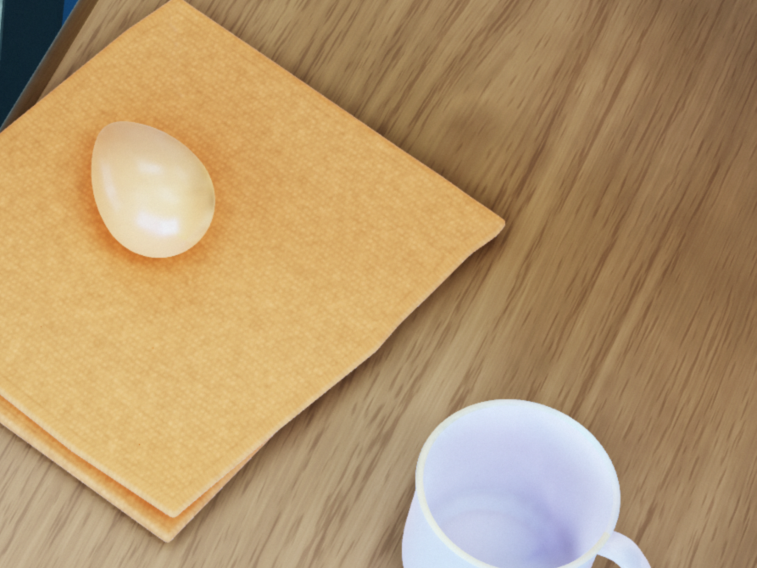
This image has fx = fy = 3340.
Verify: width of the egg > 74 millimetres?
No
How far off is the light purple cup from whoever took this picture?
About 893 millimetres
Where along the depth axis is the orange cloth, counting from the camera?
About 930 millimetres
